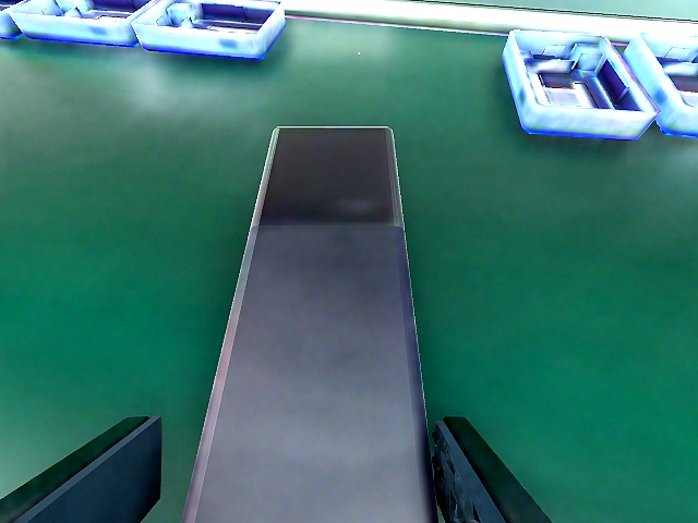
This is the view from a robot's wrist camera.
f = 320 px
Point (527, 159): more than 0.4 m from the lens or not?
no
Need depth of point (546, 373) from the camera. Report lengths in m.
Around 0.12 m.
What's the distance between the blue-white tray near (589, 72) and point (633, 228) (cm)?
Roughly 16 cm in a straight line.
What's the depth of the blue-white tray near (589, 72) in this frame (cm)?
Approximately 25 cm.
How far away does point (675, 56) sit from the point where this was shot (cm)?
26 cm from the camera.
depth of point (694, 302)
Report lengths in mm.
It's 141 mm away.
